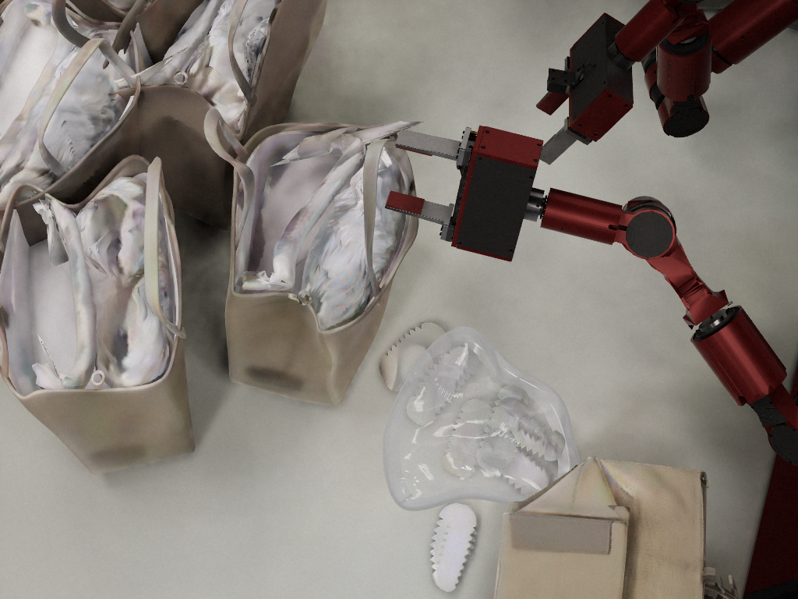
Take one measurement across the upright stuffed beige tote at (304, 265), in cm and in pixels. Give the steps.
Actual size ≈ 37.5 cm
Endpoints: (296, 399), (314, 122)
Size in the image = sqrt((314 - 296)^2 + (399 - 122)^2) = 278 px
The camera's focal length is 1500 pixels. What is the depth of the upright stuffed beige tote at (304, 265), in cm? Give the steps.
Distance from the camera = focal length * actual size / size in the image = 1500 * 37.5 / 278 = 202.3 cm
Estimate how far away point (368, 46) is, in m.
2.27
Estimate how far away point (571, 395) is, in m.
2.07
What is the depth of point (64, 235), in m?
1.80
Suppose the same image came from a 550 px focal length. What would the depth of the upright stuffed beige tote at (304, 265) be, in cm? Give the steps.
Distance from the camera = focal length * actual size / size in the image = 550 * 37.5 / 278 = 74.2 cm
